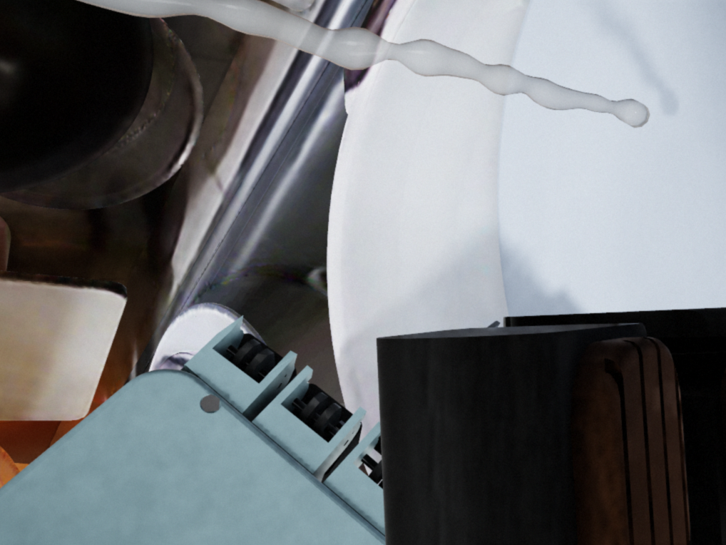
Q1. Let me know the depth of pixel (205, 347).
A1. 0.203 m

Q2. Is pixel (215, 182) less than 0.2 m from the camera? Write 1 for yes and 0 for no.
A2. 0

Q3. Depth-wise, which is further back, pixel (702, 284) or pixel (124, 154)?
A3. Pixel (124, 154)

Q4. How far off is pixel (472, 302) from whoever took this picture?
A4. 0.335 m

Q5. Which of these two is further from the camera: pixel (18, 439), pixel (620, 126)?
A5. Pixel (18, 439)

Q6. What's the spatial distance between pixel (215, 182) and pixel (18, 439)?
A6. 0.383 m

